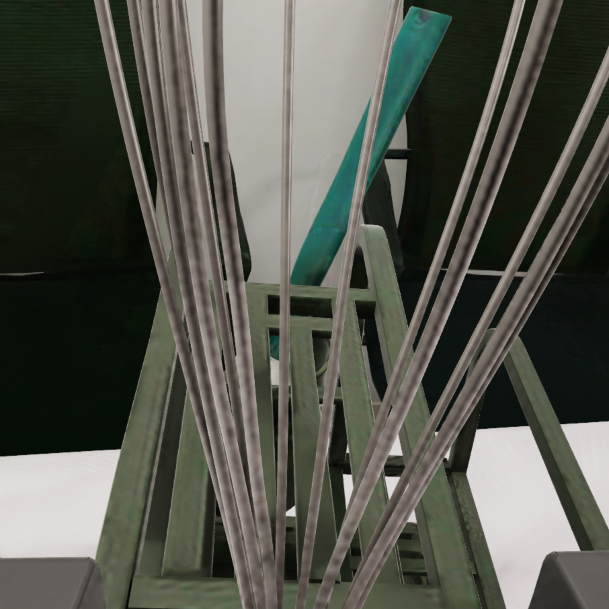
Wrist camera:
### which is nearer, the spot at pixel (x=231, y=91) or the spot at pixel (x=288, y=69)
the spot at pixel (x=288, y=69)

### which is nearer, the spot at pixel (x=258, y=252) or the spot at pixel (x=419, y=178)
the spot at pixel (x=419, y=178)

### which is nearer, the spot at pixel (x=514, y=450) or the spot at pixel (x=545, y=62)
the spot at pixel (x=514, y=450)

